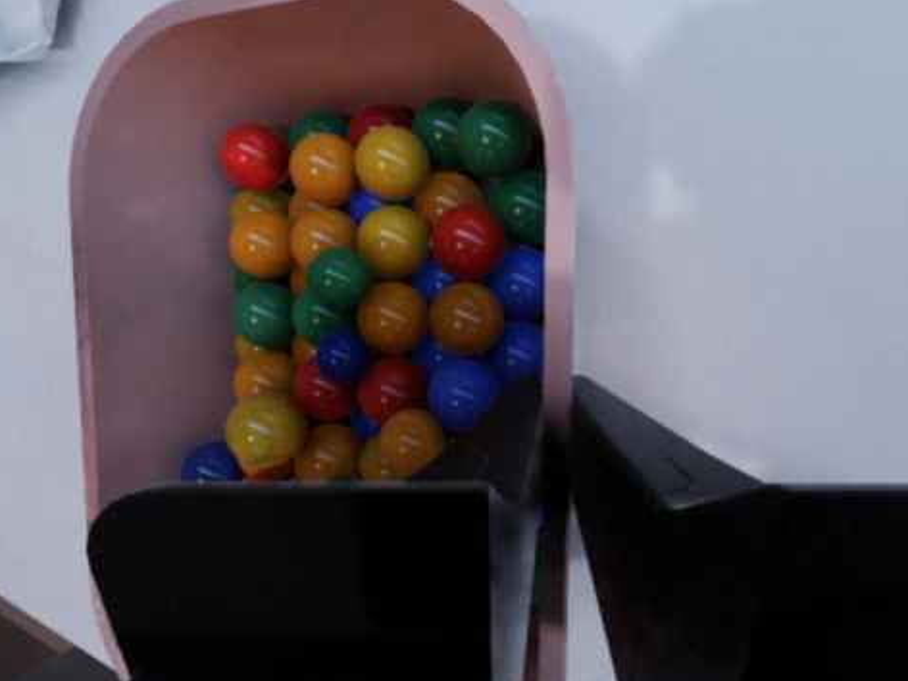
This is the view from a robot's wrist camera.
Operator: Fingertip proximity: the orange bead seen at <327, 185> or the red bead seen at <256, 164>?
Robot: the orange bead
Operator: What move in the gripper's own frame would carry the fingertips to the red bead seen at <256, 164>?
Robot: left 72 mm, then up 42 mm, then forward 47 mm
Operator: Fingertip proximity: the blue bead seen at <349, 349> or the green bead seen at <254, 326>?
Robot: the blue bead
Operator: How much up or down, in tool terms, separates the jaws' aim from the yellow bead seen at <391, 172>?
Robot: up 42 mm
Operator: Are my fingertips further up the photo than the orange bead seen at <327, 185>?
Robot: no
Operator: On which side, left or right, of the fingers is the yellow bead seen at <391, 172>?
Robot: left
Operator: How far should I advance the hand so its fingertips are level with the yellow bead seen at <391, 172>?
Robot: 29 mm
